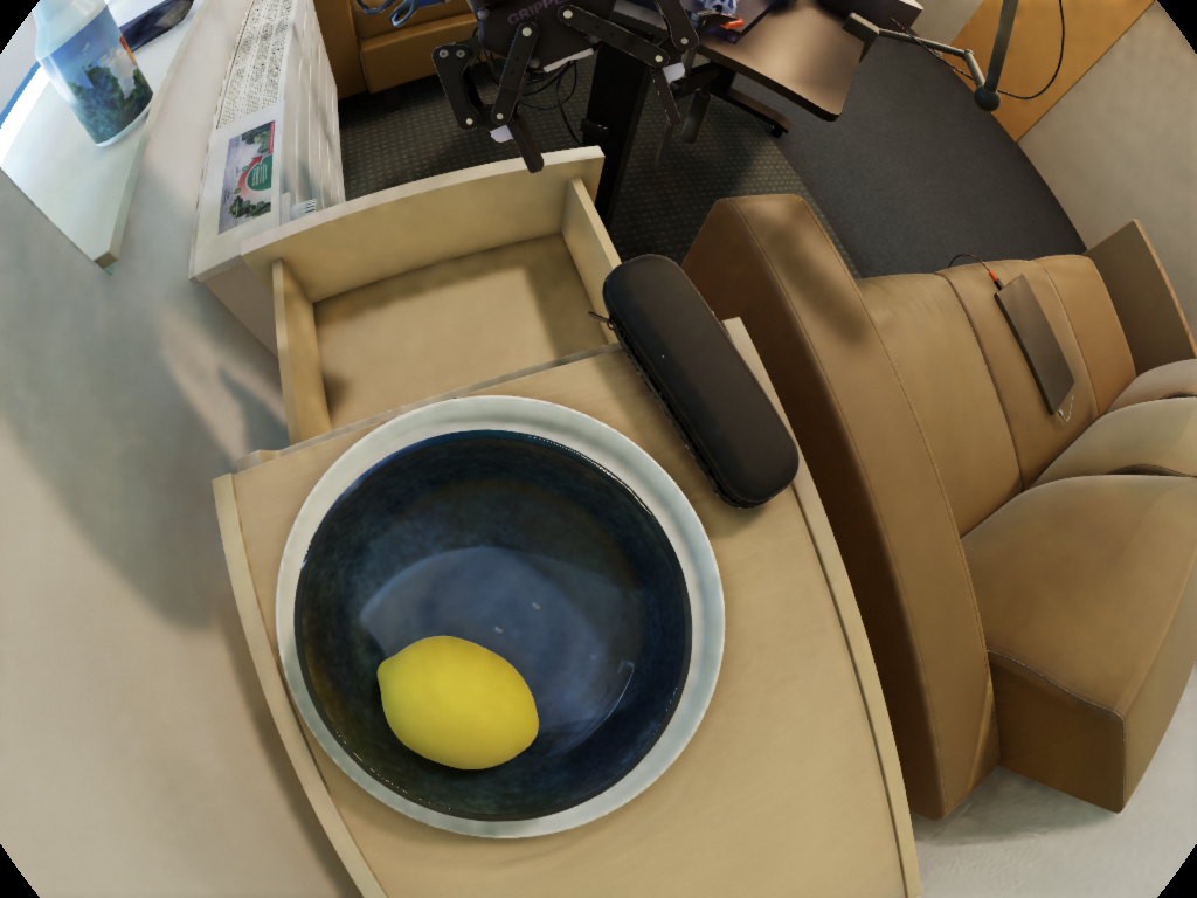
Checking: how far is the black eyeglass case @ 717,427 from my camera right now? I need it in centimeters. 28.6cm.
Longest side of the black eyeglass case @ 717,427 — how long? I need it in centimeters. 17.6cm.
If I'm looking through this camera, how far away is the yellow lemon? I need it in centimeters. 18.3cm.
How far are the yellow lemon @ 441,720 and the black eyeglass case @ 717,427 from each other? I need it in centimeters. 21.6cm.
